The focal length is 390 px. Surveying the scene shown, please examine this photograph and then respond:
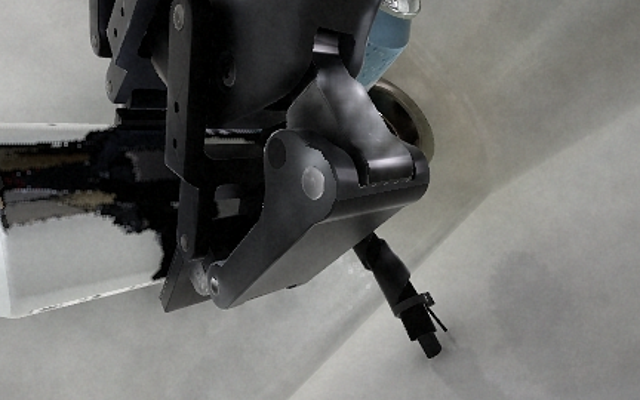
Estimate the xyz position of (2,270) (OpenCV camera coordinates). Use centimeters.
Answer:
(-7.9, 1.8, 9.2)

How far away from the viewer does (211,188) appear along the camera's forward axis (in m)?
0.099

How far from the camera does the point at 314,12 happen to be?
69mm

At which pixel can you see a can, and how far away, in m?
(92, 222), 0.103 m

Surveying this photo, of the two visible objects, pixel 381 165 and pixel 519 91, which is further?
pixel 519 91

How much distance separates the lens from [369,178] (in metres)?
0.066

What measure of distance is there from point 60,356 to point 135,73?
4.75 inches

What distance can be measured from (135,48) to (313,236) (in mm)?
85

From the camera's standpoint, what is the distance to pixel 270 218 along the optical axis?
74 millimetres

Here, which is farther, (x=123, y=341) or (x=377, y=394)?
(x=123, y=341)

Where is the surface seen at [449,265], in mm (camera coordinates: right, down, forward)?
(67, 35, 203)

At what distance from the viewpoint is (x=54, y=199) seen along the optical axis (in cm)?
9.8

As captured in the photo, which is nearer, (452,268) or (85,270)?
(85,270)

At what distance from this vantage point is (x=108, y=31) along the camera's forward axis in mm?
118

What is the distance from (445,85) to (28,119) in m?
0.363

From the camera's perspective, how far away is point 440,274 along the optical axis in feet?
0.650

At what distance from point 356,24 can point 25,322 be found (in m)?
0.174

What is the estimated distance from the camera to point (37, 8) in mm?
238
